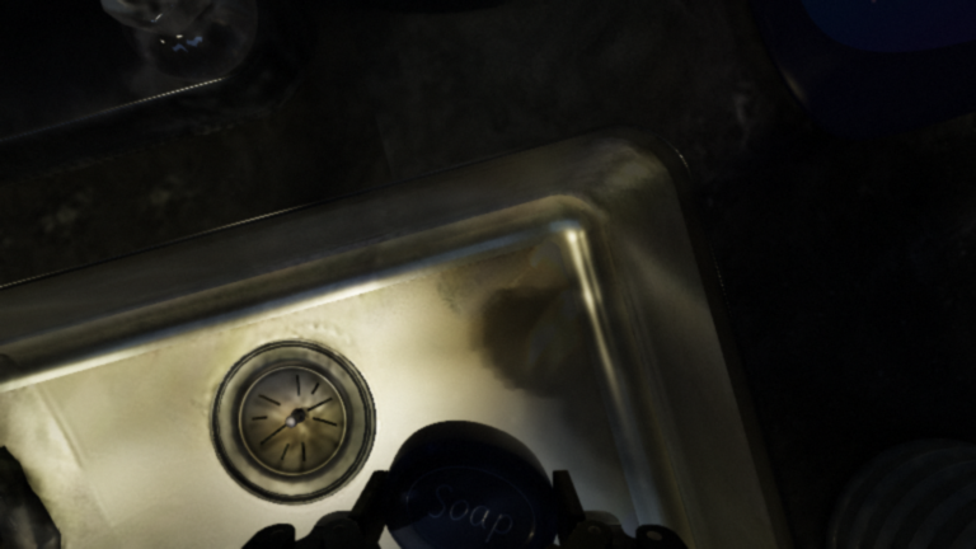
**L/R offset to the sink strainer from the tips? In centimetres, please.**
14.1 left

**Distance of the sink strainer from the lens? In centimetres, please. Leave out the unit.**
31.4

